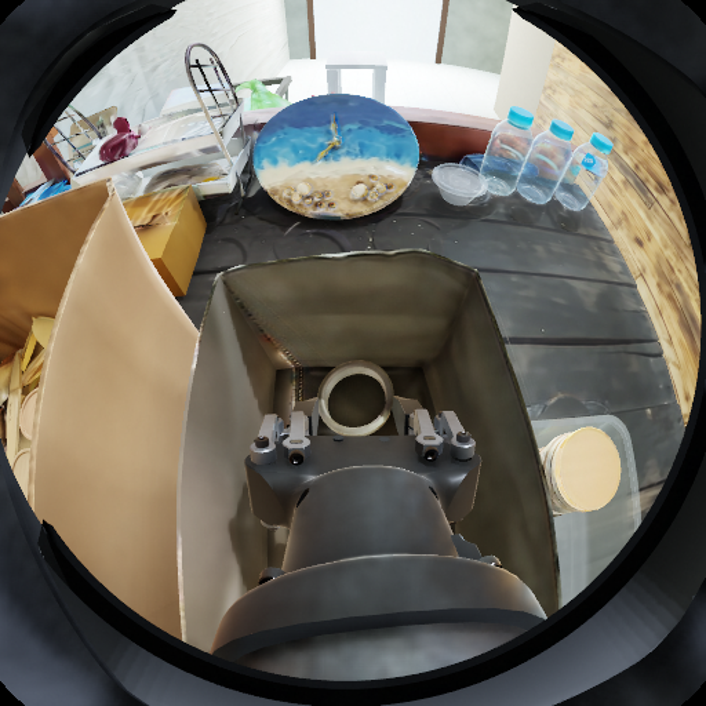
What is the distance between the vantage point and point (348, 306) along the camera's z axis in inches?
7.92

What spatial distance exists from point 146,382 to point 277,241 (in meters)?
0.247

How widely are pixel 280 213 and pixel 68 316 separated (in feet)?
1.074

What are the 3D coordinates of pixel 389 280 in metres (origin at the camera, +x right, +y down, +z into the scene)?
(0.021, -0.041, 0.185)

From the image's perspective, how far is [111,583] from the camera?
6.8 cm

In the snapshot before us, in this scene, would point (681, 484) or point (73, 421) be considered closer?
point (681, 484)

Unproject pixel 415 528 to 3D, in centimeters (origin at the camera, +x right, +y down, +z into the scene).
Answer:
(1.4, 3.9, 6.6)

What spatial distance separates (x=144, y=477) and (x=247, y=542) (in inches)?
3.50

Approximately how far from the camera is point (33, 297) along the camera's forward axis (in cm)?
17.4

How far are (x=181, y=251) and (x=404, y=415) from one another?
267mm

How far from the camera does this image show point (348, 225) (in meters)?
0.348

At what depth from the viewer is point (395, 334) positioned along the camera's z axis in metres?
0.232

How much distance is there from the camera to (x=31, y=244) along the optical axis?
0.461ft

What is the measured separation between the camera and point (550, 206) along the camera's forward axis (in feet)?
1.255

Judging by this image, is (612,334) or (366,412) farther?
(612,334)

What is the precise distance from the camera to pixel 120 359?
0.107 metres

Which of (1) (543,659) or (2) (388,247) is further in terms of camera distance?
(2) (388,247)
